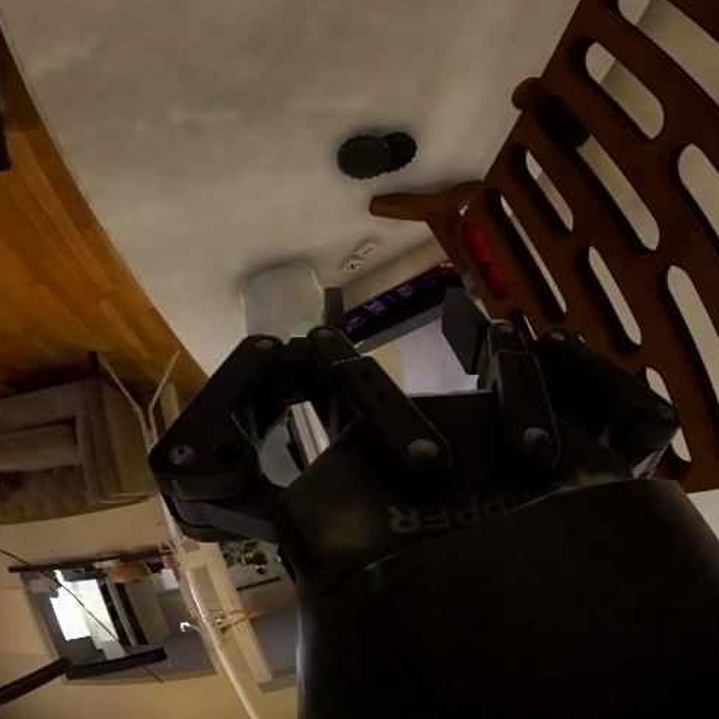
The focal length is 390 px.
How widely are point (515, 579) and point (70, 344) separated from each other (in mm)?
1879

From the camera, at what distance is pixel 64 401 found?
142.4 centimetres

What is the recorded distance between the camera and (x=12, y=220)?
693mm

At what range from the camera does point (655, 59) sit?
0.08 meters

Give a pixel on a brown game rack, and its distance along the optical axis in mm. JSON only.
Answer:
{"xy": [649, 309], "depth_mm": 131}

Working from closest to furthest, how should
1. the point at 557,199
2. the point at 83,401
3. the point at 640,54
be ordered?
the point at 640,54, the point at 557,199, the point at 83,401

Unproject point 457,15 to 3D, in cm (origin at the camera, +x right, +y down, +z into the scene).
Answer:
(5.1, -16.4, 13.2)

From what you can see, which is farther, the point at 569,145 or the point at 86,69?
the point at 569,145

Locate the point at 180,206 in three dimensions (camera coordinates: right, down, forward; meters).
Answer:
(-0.105, -0.087, 0.198)

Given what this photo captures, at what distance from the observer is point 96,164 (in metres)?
0.14

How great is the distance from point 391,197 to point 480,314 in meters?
0.16

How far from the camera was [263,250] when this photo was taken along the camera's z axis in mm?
276

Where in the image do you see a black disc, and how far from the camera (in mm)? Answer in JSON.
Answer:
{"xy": [363, 152], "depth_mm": 202}

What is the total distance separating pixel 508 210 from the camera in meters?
0.36

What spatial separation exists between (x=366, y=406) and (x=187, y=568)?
6.691 ft

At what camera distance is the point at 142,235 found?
20.7 centimetres

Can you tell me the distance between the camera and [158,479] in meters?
0.07

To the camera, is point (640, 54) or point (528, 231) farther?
point (528, 231)

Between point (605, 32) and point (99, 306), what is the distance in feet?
5.20
